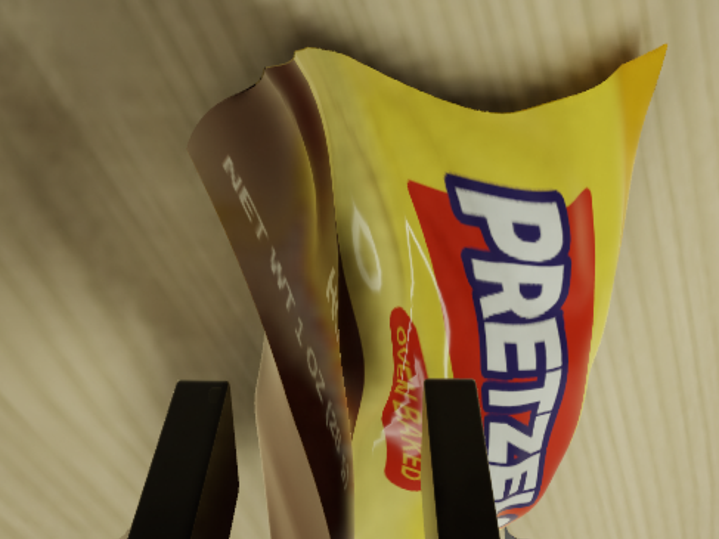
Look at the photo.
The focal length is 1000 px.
Report the depth value at the yellow snack packet at (515,265).
=> Roughly 6.5 in.
Report the depth value at the point at (549,64).
=> Roughly 7.2 in.
Report the depth value at the point at (163,172).
=> Roughly 6.3 in.
Report the depth value at the point at (294,332).
=> Roughly 4.5 in.
Report the depth value at the point at (496,451).
=> Roughly 6.9 in.
Report the depth value at the point at (98,194).
=> Roughly 6.1 in.
What depth would a depth sensor at the camera report for the point at (171,55)?
=> Roughly 5.9 in.
Please compute the straight-line distance between the yellow snack packet at (515,265) and the point at (294,332).
=> Roughly 2.3 in.
